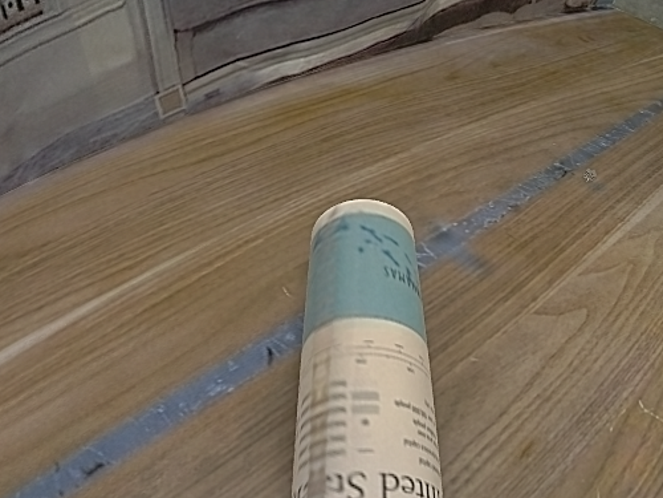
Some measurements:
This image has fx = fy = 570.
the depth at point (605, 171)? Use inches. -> 18.5
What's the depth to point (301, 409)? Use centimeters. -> 23.5
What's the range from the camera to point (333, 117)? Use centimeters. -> 51.1
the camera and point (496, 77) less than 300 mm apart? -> No.
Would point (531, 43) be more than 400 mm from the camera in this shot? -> Yes.
